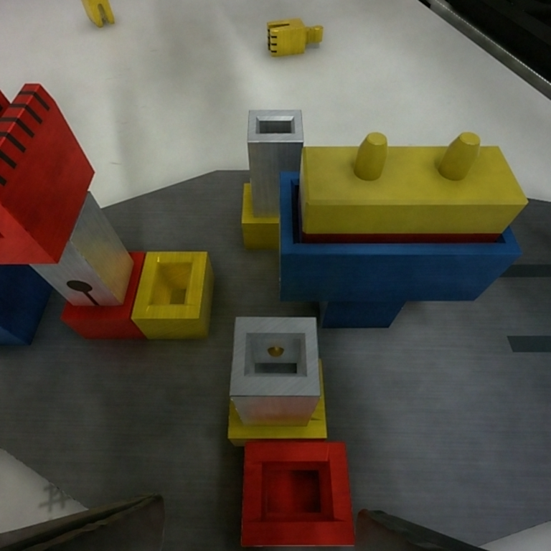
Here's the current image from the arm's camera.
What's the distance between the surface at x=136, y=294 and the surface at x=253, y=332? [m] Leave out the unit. 0.081
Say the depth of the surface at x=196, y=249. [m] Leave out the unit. 0.188
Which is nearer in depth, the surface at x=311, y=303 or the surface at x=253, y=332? surface at x=253, y=332
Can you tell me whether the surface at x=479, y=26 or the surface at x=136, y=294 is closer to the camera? surface at x=136, y=294
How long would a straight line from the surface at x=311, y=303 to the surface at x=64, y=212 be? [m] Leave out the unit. 0.109
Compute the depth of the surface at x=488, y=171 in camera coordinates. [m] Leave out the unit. 0.098
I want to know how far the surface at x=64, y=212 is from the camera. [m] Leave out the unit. 0.106
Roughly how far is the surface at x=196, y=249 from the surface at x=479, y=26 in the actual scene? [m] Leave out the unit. 0.380
